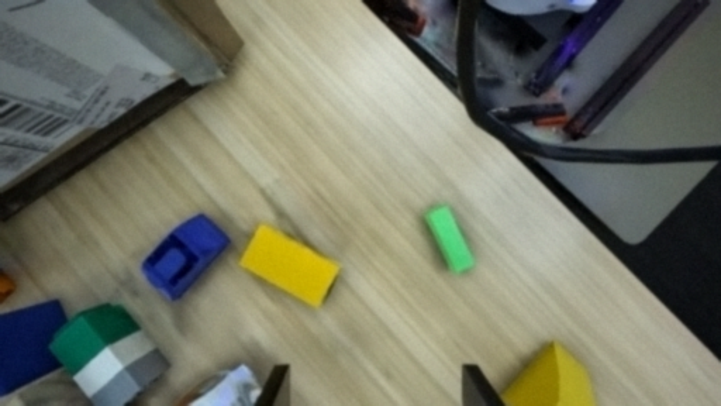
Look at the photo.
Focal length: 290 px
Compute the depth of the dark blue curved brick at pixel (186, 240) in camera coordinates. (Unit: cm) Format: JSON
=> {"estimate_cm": 21.0}
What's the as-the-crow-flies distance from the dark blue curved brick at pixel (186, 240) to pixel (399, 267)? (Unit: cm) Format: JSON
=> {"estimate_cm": 15.8}
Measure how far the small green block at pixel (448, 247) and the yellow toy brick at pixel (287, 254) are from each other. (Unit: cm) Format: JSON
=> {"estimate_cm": 11.5}
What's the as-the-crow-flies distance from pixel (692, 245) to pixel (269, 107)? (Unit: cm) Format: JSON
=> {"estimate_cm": 162.9}
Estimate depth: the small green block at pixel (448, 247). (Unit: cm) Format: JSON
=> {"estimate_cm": 21.3}
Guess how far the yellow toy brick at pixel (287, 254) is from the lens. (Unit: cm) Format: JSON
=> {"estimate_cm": 20.4}
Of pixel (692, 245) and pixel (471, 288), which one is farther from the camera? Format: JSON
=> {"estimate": "pixel (692, 245)"}
